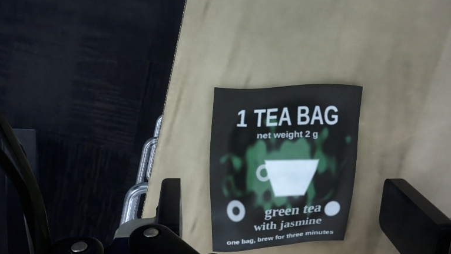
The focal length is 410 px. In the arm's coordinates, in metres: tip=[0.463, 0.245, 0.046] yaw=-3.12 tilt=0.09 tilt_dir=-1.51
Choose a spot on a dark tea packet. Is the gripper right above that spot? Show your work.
Dark tea packet: at (291, 174)
Where the gripper would land: (273, 181)
Error right in the picture ≈ 0.008 m
Error up in the picture ≈ 0.004 m
Picture right, in the arm's axes = (cos(yaw), sin(yaw)) = (cos(-3.12), sin(-3.12)) = (-1.000, -0.022)
Picture up, in the arm's axes = (-sin(yaw), cos(yaw)) = (0.022, -1.000)
Move = error right × picture right + error up × picture up = 0.008 × (-1.000, -0.022) + 0.004 × (0.022, -1.000) = (-0.008, -0.004) m
Target = tip + move = (0.463, 0.245) + (-0.008, -0.004) = (0.455, 0.241) m
Length of the move = √((-0.008)² + (-0.004)²) = 0.009 m
Lined up (within 0.02 m)? 0.009 < 0.02, so yes
